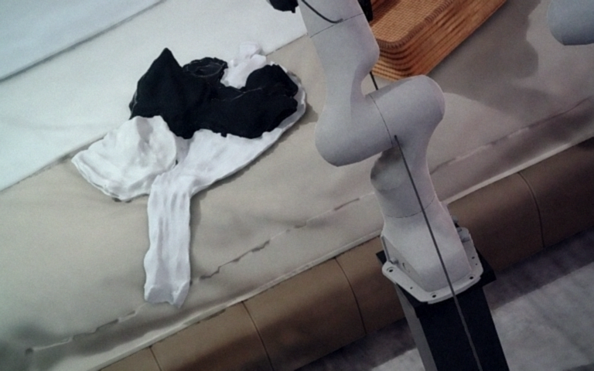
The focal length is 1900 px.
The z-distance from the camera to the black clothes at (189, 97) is 4.26 meters.
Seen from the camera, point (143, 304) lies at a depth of 4.12 meters.
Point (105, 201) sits 4.22 meters from the camera.
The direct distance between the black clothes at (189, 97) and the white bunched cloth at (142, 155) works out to 0.17 meters.
